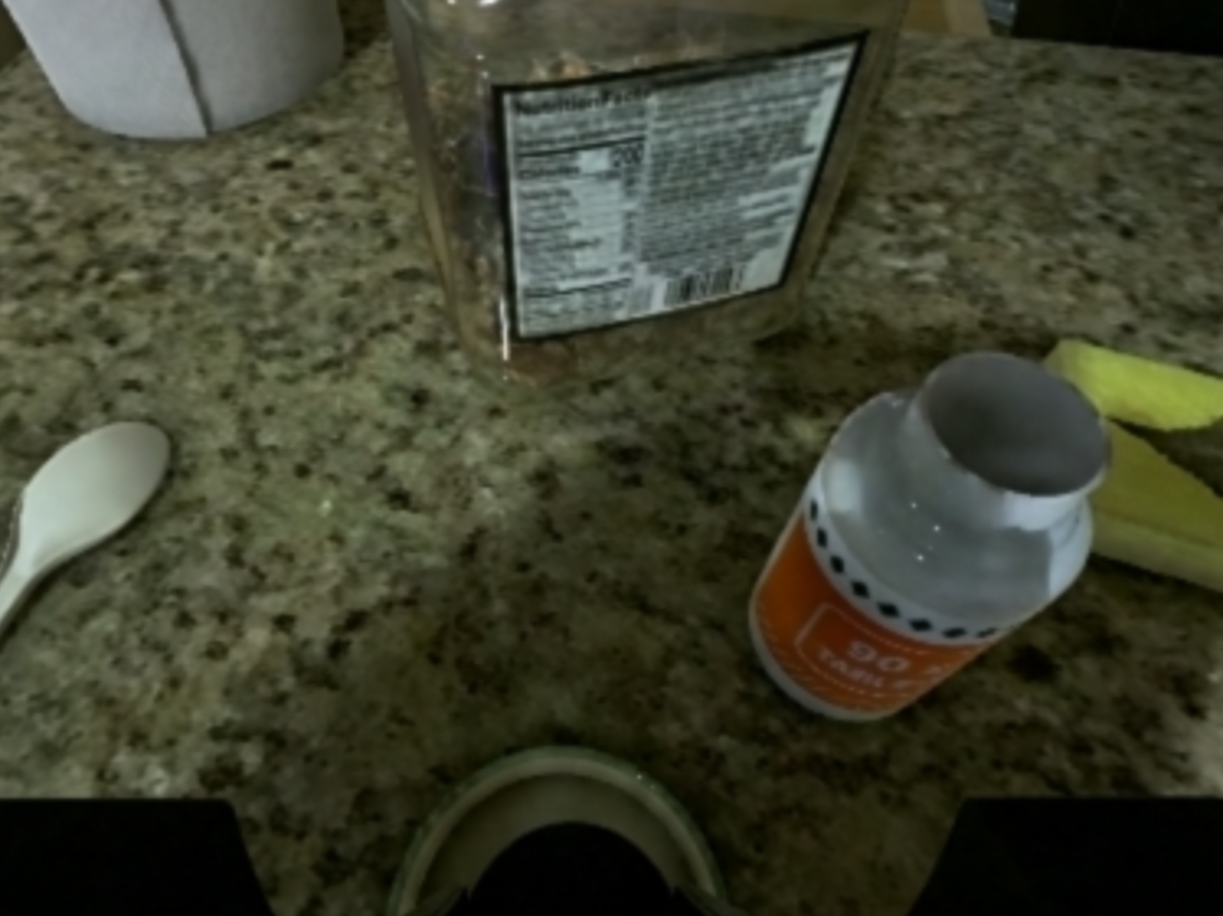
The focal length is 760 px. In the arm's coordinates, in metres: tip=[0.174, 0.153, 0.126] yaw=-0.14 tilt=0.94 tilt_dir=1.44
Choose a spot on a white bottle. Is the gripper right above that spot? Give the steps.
White bottle: pixel (985, 515)
Spot straight below the gripper: (563, 912)
Gap right in the image ≈ 0.070 m
Gap up in the image ≈ 0.053 m
Image right, in the arm's axes = (cos(yaw), sin(yaw)) = (cos(-0.14), sin(-0.14)) = (0.990, -0.140)
Image up, in the arm's axes = (-sin(yaw), cos(yaw)) = (0.140, 0.990)
Move = gap right * image right + gap up * image up = 0.070 * (0.990, -0.140) + 0.053 * (0.140, 0.990) = (0.077, 0.043) m
New position = tip + move = (0.174, 0.153) + (0.077, 0.043) = (0.251, 0.196) m
Distance to move = sqrt(0.077^2 + 0.043^2) = 0.088 m
Lined up (within 0.02 m)? 0.088 >= 0.02, so no
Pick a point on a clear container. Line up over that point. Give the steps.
Clear container: pixel (645, 93)
Spot straight below the gripper: (563, 912)
Gap right in the image ≈ 0.017 m
Gap up in the image ≈ 0.153 m
Image right, in the arm's axes = (cos(yaw), sin(yaw)) = (cos(-0.14), sin(-0.14)) = (0.990, -0.140)
Image up, in the arm's axes = (-sin(yaw), cos(yaw)) = (0.140, 0.990)
Move = gap right * image right + gap up * image up = 0.017 * (0.990, -0.140) + 0.153 * (0.140, 0.990) = (0.038, 0.149) m
New position = tip + move = (0.174, 0.153) + (0.038, 0.149) = (0.212, 0.302) m
Distance to move = sqrt(0.038^2 + 0.149^2) = 0.154 m
Already lined up (within 0.02 m)? 0.154 >= 0.02, so no
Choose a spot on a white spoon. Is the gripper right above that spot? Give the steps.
White spoon: pixel (67, 498)
Spot straight below the gripper: (563, 912)
Gap right in the image ≈ -0.144 m
Gap up in the image ≈ 0.100 m
Image right, in the arm's axes = (cos(yaw), sin(yaw)) = (cos(-0.14), sin(-0.14)) = (0.990, -0.140)
Image up, in the arm's axes = (-sin(yaw), cos(yaw)) = (0.140, 0.990)
Move = gap right * image right + gap up * image up = -0.144 * (0.990, -0.140) + 0.100 * (0.140, 0.990) = (-0.129, 0.119) m
New position = tip + move = (0.174, 0.153) + (-0.129, 0.119) = (0.045, 0.272) m
Distance to move = sqrt((-0.129)^2 + 0.119^2) = 0.176 m
Lined up (within 0.02 m)? 0.176 >= 0.02, so no
